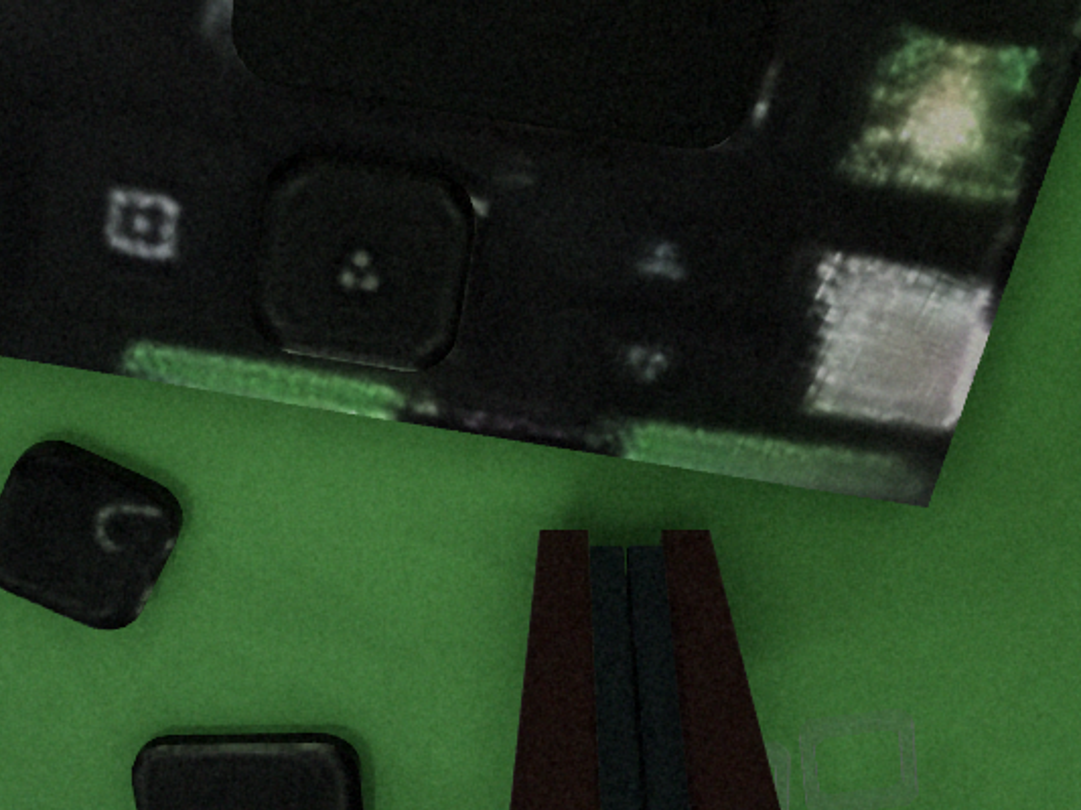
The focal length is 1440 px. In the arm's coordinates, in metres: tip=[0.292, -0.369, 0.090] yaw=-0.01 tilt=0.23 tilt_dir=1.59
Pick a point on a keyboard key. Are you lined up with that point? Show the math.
Keyboard key: at (315, 275)
Where the gripper would land: (619, 598)
Offset right in the picture ≈ -0.025 m
Offset up in the picture ≈ 0.034 m
Picture right, in the arm's axes = (cos(yaw), sin(yaw)) = (cos(-0.01), sin(-0.01)) = (1.000, -0.010)
Picture up, in the arm's axes = (-sin(yaw), cos(yaw)) = (0.010, 1.000)
Move = offset right × picture right + offset up × picture up = -0.025 × (1.000, -0.010) + 0.034 × (0.010, 1.000) = (-0.025, 0.034) m
Goal = tip + move = (0.292, -0.369) + (-0.025, 0.034) = (0.267, -0.335) m
Length of the move = √((-0.025)² + 0.034²) = 0.042 m
Lined up (within 0.02 m)? 0.042 ≥ 0.02, so no
